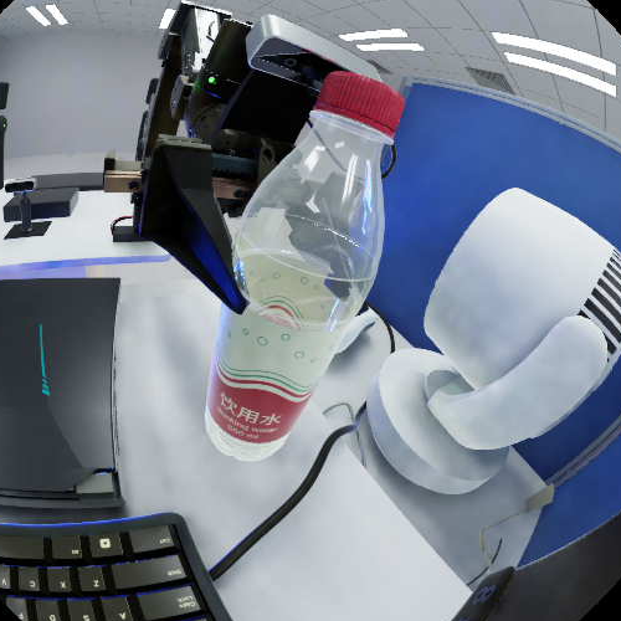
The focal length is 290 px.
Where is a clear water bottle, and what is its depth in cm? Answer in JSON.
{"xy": [329, 261], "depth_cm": 9.6}
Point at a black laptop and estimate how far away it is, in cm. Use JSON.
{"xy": [4, 411], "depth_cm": 10.6}
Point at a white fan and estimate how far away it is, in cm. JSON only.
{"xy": [533, 328], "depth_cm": 15.0}
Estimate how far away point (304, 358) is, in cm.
12.2
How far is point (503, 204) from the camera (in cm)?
18.3
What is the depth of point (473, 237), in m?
0.191
